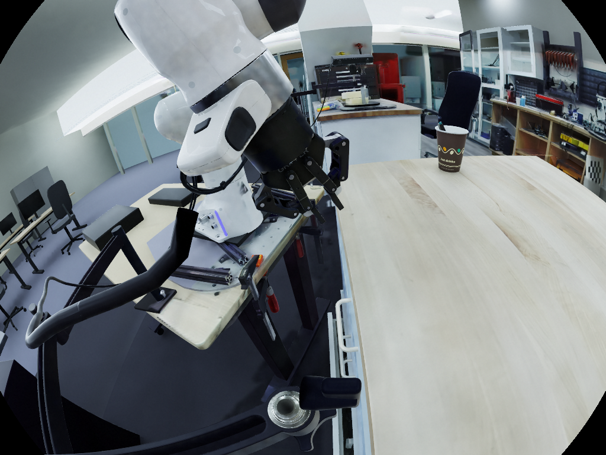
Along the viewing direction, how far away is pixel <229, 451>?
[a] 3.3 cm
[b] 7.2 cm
[b]
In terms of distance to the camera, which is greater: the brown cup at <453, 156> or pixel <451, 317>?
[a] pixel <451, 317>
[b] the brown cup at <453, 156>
[b]
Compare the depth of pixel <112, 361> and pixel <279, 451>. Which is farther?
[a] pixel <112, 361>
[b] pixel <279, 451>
[a]
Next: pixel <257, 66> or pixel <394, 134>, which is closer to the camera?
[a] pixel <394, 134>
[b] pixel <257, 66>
[b]
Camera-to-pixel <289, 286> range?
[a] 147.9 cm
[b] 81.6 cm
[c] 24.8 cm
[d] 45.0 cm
[a]
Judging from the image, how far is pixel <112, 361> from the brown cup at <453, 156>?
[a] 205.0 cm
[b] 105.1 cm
[a]
